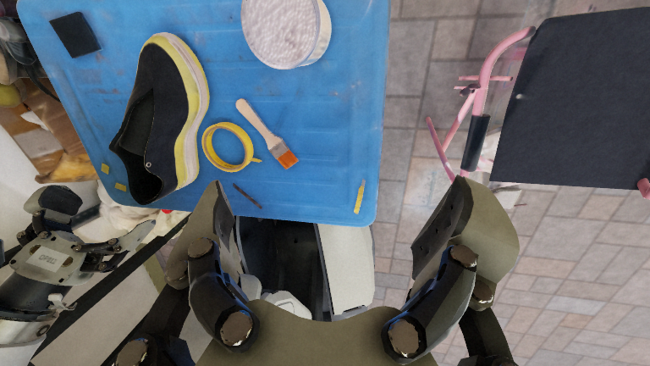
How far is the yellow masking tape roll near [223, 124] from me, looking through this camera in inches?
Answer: roughly 14.3 inches
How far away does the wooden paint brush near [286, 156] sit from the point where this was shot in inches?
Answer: roughly 15.1 inches
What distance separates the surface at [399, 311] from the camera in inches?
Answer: roughly 2.5 inches
